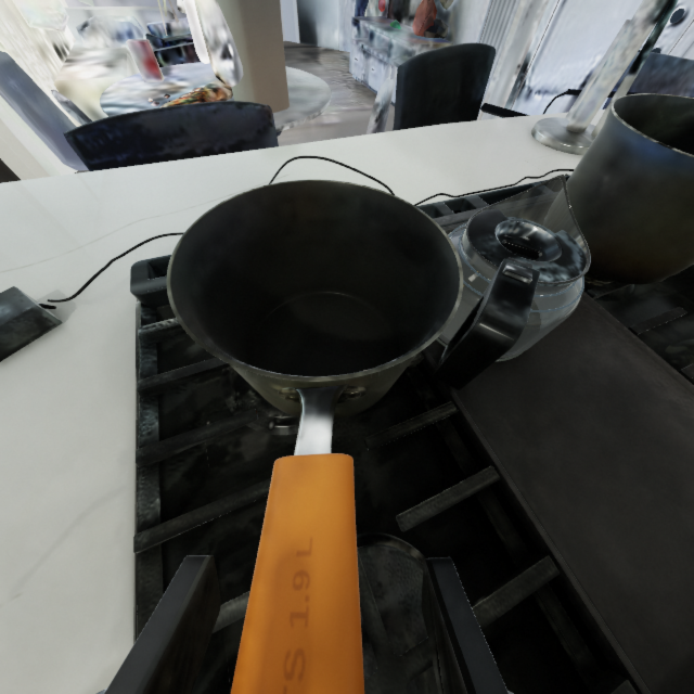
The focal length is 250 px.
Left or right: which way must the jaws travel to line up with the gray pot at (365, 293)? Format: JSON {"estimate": "right"}
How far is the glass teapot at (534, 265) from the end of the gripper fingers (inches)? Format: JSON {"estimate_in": 8.7}
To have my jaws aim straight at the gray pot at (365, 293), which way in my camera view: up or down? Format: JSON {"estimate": "up"}
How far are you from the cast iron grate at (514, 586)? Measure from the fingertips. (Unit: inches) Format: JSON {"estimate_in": 6.6}
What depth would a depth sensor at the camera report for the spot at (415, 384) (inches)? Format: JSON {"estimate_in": 10.1}
